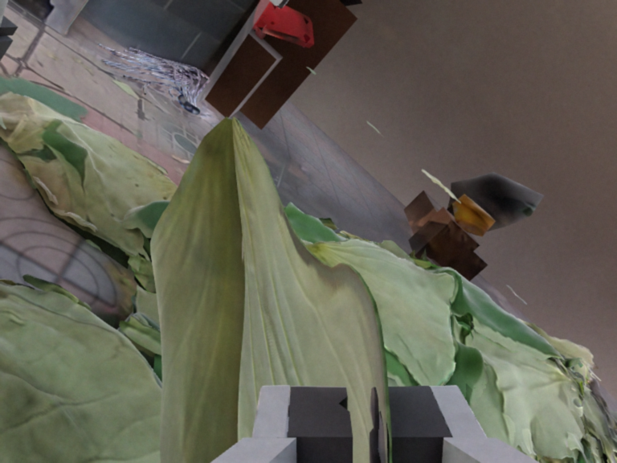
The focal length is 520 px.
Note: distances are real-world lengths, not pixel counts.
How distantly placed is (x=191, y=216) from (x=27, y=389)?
0.23 meters

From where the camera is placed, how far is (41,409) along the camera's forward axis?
1.391 feet

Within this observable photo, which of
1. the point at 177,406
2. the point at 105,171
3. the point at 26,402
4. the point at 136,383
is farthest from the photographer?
the point at 105,171

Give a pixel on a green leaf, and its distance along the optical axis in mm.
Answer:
[484, 312], 1050 mm

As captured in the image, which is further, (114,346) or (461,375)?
(461,375)

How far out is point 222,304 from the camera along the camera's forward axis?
31.6cm

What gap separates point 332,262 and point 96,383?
1.445 ft

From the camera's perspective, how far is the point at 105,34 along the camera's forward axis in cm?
178.7

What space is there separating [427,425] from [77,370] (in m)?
0.51

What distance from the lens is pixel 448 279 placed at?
3.308ft

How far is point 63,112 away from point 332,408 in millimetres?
1219

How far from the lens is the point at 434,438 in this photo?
74 mm

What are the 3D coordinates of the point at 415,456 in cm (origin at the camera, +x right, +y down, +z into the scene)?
(1.5, 3.2, 7.5)

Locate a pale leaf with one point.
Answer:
(547, 405)

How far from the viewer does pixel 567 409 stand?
104.3 centimetres

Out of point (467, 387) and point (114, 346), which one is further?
point (467, 387)

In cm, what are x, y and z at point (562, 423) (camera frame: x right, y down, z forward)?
(49.1, 37.0, 100.3)

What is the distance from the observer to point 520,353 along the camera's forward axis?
3.383 feet

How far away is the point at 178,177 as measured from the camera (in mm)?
1332
